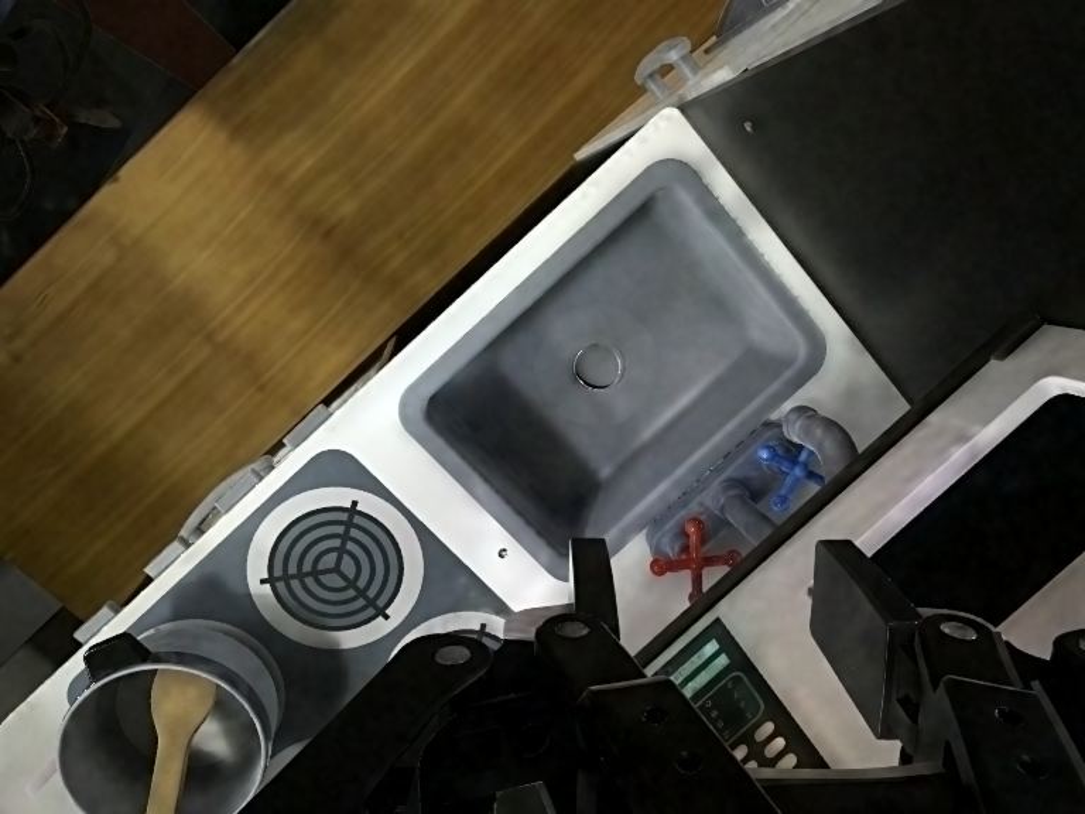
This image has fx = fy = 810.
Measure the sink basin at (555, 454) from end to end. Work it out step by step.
Physical size ≈ 25.4 cm
Endpoints: (478, 502), (755, 248)
Apparent size = √((755 − 478)² + (502 − 248)²) = 376 px
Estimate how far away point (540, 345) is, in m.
0.609
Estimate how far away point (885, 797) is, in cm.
9.0
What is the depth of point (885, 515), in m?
0.327
